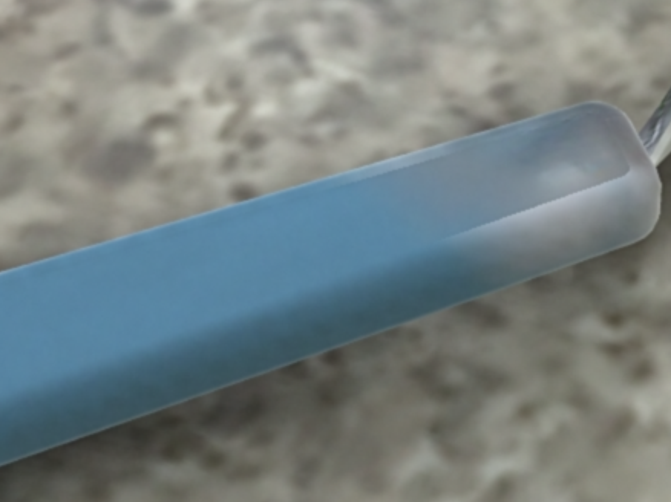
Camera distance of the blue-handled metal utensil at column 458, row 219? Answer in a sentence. The camera depth at the blue-handled metal utensil at column 458, row 219 is 24 centimeters.
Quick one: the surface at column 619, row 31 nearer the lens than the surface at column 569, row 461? no
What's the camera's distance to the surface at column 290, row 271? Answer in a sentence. In this image, the depth of the surface at column 290, row 271 is roughly 23 centimeters.
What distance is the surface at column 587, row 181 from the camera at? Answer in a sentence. In camera coordinates, the surface at column 587, row 181 has a depth of 24 centimeters.
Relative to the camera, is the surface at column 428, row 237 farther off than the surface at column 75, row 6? no
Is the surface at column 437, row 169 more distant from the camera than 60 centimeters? no
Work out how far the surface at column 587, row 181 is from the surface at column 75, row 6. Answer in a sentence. Measured in 3D, the distance from the surface at column 587, row 181 to the surface at column 75, row 6 is 7 centimeters.
